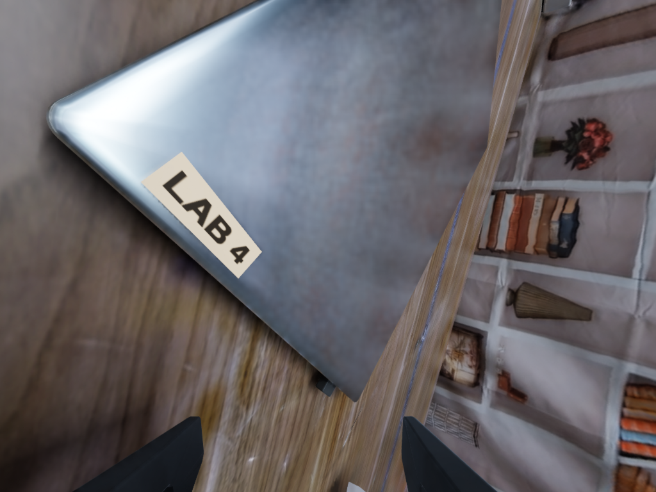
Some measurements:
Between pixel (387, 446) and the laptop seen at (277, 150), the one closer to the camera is the laptop seen at (277, 150).
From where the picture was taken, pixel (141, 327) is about 8.9 cm away.
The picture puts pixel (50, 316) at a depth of 7.1 cm.
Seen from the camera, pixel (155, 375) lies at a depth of 9.7 cm.
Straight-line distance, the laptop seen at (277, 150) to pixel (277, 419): 16.1 cm.
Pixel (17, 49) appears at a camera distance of 5.7 cm.
